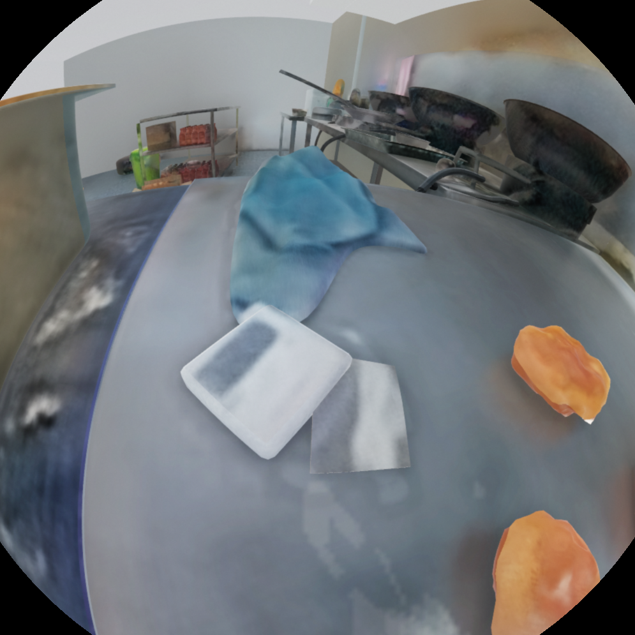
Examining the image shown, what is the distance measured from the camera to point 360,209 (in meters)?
0.23

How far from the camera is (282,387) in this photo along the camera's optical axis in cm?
9.8

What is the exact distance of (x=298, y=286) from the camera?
13.7 centimetres

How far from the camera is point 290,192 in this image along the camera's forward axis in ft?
0.72

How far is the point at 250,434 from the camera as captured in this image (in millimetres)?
84

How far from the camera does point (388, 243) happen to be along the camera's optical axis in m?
0.21

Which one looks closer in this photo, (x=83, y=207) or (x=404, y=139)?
(x=83, y=207)

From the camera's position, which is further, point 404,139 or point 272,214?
point 404,139

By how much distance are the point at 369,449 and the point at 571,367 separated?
13.1 centimetres

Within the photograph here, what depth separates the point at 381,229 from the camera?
0.697 ft

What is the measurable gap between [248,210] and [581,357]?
0.855 ft

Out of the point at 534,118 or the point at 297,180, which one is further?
the point at 534,118

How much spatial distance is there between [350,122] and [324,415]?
4.476 feet

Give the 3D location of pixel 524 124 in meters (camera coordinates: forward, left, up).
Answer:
(0.385, -0.508, 0.474)

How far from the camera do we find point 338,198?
224 mm

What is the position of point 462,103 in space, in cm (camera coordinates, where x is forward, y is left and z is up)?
(63.9, -52.6, 78.0)

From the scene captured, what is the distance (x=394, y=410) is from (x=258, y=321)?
0.07m
